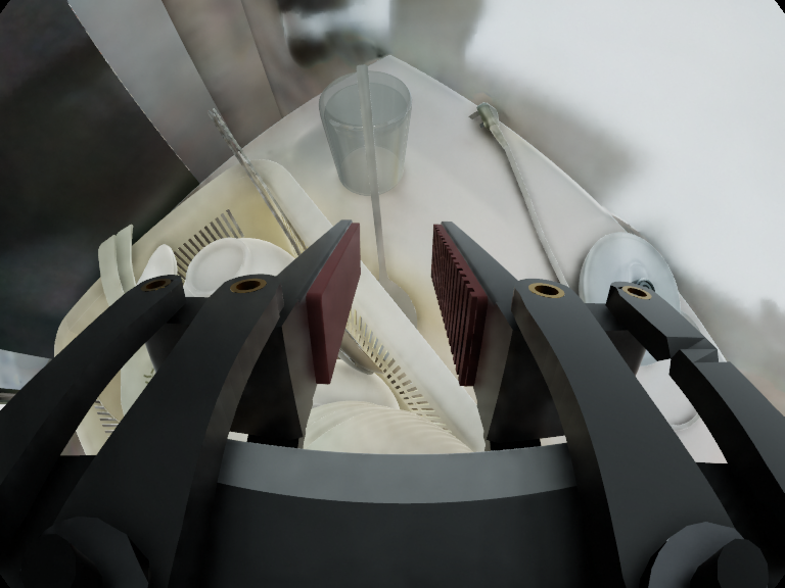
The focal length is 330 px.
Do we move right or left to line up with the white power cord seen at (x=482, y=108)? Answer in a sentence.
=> The side of the gripper that the white power cord seen at (x=482, y=108) is on is the right.
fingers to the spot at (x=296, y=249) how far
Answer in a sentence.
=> The distance separating the spot at (x=296, y=249) from the fingertips is 13.2 cm.
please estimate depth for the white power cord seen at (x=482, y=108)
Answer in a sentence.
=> The distance from the camera to the white power cord seen at (x=482, y=108) is 35.0 cm.
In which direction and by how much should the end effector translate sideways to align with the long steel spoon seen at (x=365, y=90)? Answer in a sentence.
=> The arm's lateral step to align the jaws with the long steel spoon seen at (x=365, y=90) is 2.4 cm left.
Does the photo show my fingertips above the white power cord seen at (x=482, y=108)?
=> No.
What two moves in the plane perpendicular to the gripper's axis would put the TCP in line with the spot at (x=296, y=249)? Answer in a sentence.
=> To line the gripper up with the spot at (x=296, y=249) in its own frame, it should move 7.3 cm left and 2.9 cm down.
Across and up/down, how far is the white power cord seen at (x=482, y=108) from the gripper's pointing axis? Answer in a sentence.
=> The sideways and vertical offset from the gripper's axis to the white power cord seen at (x=482, y=108) is 10.5 cm right and 10.2 cm up.
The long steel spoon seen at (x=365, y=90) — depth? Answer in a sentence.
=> From where the picture was taken, the long steel spoon seen at (x=365, y=90) is about 22.3 cm away.
